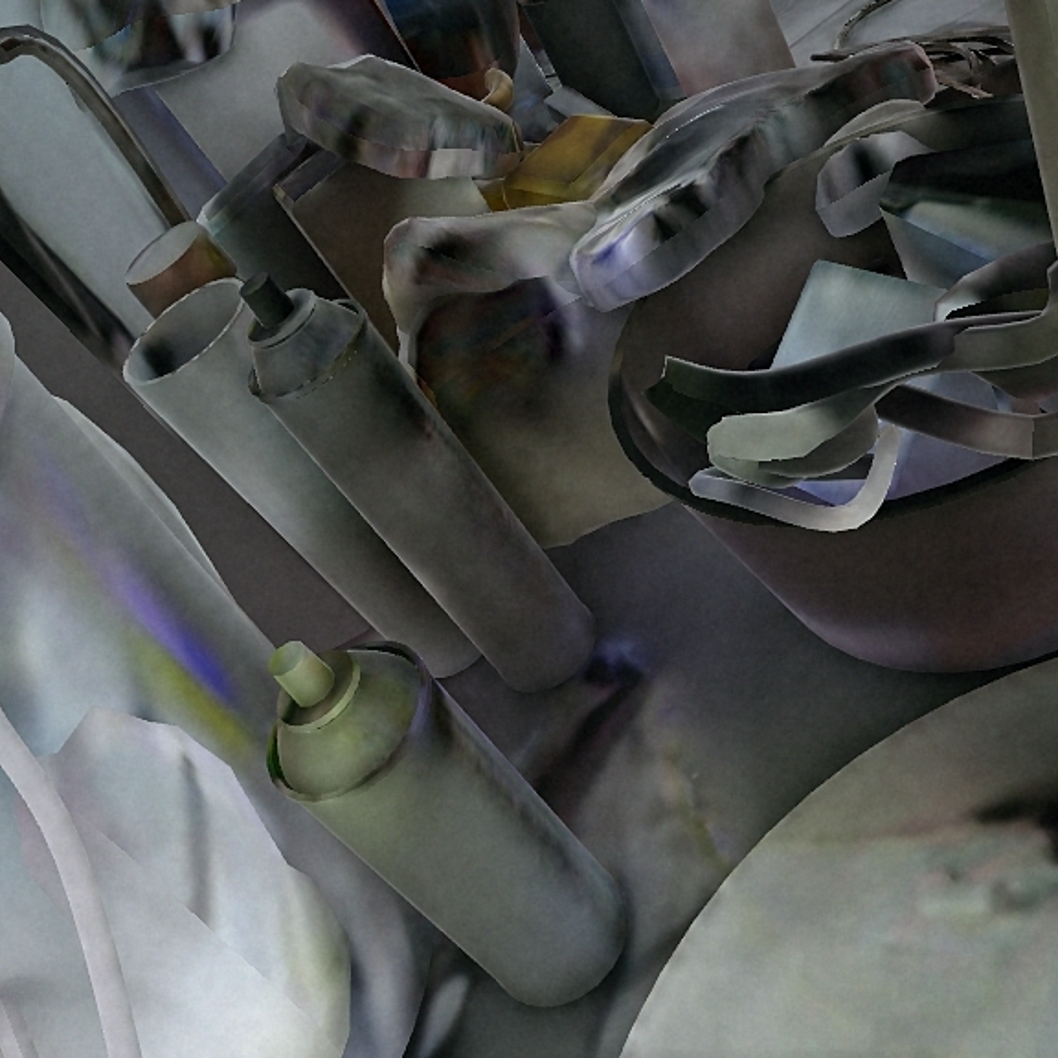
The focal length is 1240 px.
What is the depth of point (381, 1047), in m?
0.493
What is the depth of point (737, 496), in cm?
34.1
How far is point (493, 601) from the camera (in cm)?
55.8
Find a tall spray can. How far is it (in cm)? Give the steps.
Location: (428, 754)
Opposite edges: (378, 876), (501, 753)
Size in the image = sqrt((501 - 378)**2 + (876 - 753)**2) = 174 px
Actual size ~ 5.9 cm
Depth = focal length * actual size / size in the image = 1240 * 5.9 / 174 = 42.0 cm
